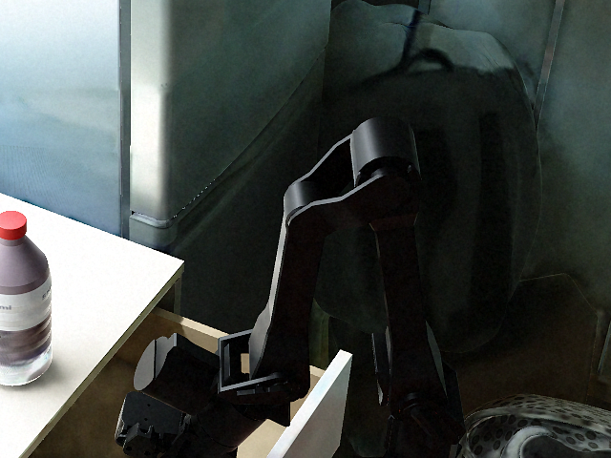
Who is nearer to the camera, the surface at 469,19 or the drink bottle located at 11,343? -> The drink bottle located at 11,343.
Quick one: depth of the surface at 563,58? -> ~2.59 m.
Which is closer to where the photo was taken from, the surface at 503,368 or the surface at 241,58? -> The surface at 241,58.
